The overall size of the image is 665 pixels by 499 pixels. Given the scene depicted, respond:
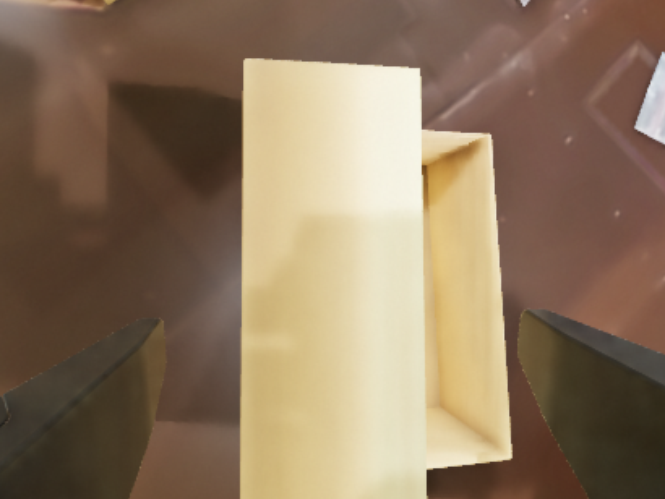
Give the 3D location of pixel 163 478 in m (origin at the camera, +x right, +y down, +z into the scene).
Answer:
(-0.070, 0.094, 0.235)

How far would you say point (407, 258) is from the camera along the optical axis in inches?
4.65

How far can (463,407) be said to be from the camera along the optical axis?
0.250 metres

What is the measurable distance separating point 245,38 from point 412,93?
14.7cm

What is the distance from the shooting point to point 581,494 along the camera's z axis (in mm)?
294

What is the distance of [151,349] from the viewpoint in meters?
0.096

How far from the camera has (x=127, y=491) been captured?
87 millimetres

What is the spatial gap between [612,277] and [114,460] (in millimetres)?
281

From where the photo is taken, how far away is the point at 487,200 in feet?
0.737

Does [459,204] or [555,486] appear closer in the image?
[459,204]

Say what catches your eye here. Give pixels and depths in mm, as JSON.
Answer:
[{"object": "brown box", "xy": [390, 373], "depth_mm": 119}]

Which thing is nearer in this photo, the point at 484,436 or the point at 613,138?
the point at 484,436

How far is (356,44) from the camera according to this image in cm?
25.3

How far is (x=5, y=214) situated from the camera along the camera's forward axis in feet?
0.700

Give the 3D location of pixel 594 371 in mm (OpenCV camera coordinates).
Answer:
(40, 18, 87)

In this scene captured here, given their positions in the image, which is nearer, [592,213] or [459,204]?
[459,204]

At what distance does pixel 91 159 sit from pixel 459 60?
18.0cm

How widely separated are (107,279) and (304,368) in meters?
0.138
